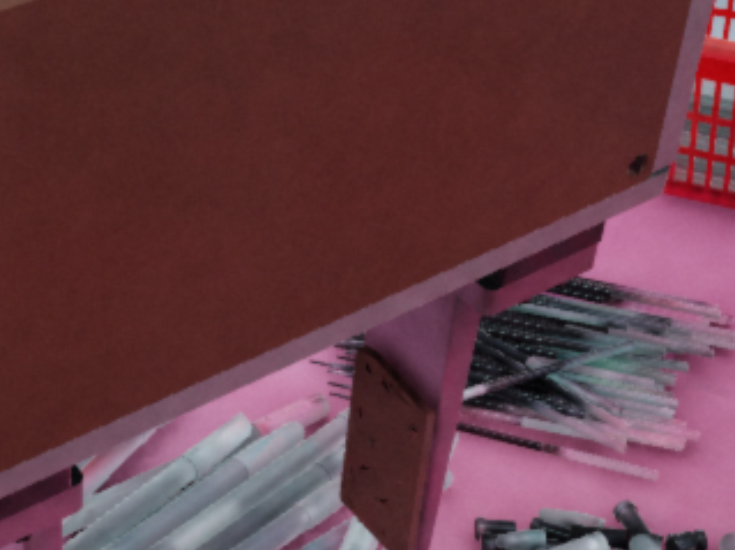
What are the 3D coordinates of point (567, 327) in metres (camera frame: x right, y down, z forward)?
(0.084, 0.022, 0.835)

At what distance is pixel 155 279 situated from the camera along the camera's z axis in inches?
10.63

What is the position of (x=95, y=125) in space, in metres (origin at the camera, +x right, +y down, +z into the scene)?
(-0.034, -0.019, 0.245)

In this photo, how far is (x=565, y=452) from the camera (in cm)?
77.6

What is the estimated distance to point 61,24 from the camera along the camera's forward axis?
23.1 cm

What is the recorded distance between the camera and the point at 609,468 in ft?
2.533

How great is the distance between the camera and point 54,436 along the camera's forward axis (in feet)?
0.907

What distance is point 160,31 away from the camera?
24.2cm

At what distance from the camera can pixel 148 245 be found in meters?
0.265

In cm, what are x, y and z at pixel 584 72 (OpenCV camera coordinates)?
(3.3, -3.1, 30.5)

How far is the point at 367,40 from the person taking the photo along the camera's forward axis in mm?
268

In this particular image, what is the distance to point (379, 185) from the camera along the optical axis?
0.289m
